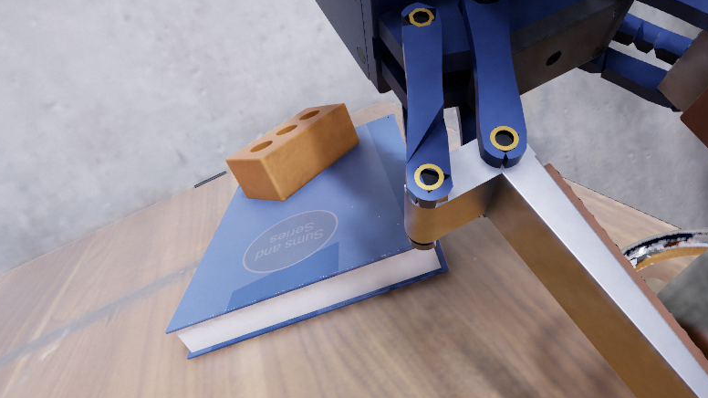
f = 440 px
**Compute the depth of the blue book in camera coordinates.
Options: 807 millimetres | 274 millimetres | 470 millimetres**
274 millimetres

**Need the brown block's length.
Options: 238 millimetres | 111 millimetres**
111 millimetres

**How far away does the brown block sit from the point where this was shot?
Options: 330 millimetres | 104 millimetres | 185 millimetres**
330 millimetres

